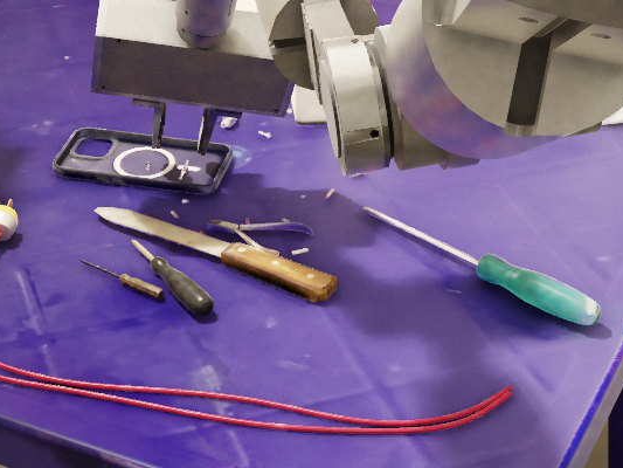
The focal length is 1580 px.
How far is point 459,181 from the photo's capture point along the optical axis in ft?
4.636

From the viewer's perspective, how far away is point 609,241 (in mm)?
1332

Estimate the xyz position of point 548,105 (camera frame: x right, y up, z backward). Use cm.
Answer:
(9.3, 5.0, -62.4)

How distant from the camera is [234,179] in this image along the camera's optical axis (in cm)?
141.7

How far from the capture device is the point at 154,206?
138.0cm

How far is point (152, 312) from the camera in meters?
1.248

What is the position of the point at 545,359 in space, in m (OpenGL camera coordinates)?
(0.177, -0.095, -1.197)

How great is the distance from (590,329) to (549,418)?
0.380ft

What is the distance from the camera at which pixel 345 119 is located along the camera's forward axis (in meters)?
0.850

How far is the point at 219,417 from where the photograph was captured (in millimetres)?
1135

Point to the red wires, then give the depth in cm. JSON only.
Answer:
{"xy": [203, 393], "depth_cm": 115.8}

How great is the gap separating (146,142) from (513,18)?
3.015 feet

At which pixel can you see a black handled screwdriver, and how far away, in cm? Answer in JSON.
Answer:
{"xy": [173, 282], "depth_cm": 125.9}

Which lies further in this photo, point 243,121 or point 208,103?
point 243,121

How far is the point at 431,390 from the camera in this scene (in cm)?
116.7

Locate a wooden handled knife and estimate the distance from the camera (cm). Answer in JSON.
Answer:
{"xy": [297, 283], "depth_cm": 125.9}

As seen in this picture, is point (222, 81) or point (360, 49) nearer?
point (360, 49)

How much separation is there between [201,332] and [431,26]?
0.639m

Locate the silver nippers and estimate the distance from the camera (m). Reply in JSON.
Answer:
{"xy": [234, 228], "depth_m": 1.339}

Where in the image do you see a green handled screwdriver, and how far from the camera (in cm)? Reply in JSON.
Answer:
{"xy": [534, 294], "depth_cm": 123.7}

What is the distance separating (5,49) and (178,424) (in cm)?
63.4

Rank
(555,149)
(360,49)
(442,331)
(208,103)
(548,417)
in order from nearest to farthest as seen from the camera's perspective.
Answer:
(360,49)
(548,417)
(442,331)
(208,103)
(555,149)
